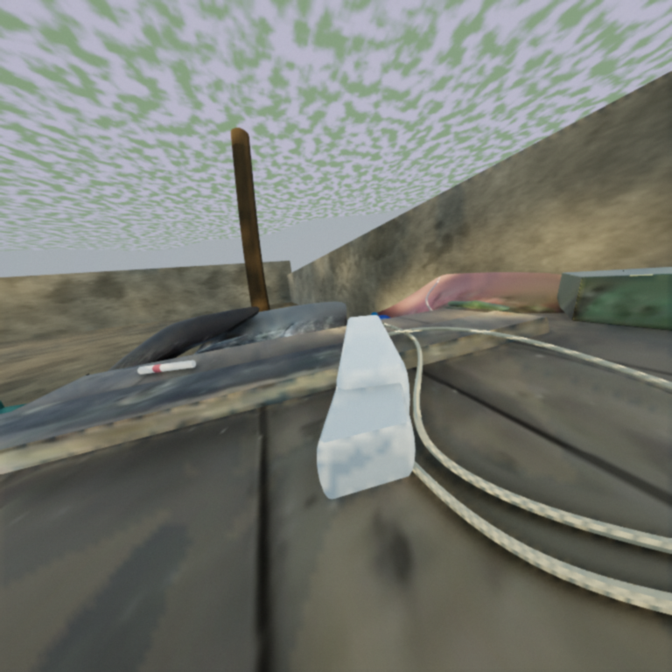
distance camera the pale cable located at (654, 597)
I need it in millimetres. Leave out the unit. 47
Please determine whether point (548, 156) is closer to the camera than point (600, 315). no
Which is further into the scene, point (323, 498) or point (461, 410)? point (461, 410)
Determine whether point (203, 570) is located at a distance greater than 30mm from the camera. yes
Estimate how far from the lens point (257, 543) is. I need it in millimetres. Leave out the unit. 67
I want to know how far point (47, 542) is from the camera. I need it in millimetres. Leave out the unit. 74
